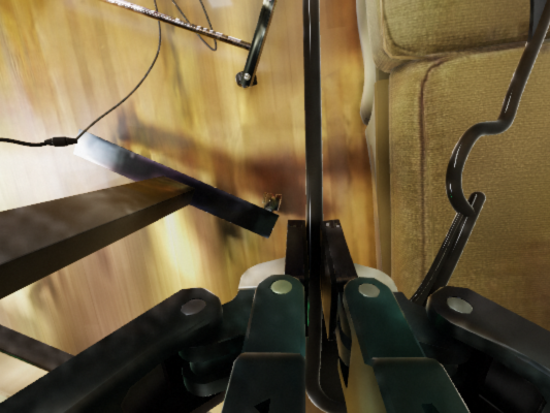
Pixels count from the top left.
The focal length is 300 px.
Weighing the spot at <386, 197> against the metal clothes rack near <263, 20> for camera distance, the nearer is the spot at <386, 197>.
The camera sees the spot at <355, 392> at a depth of 6 cm.
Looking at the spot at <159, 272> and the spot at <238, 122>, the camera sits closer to the spot at <238, 122>.
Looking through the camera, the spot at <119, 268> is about 108 cm away.
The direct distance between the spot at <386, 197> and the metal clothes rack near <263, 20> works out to 54 cm.
